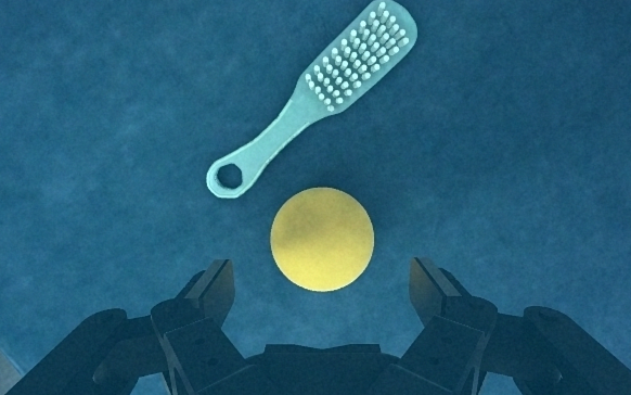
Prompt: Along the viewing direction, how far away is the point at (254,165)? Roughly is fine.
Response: 22 centimeters

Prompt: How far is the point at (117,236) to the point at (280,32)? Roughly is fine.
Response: 19 centimeters

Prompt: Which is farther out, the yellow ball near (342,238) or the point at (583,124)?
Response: The point at (583,124)

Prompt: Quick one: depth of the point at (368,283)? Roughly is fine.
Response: 24 centimeters

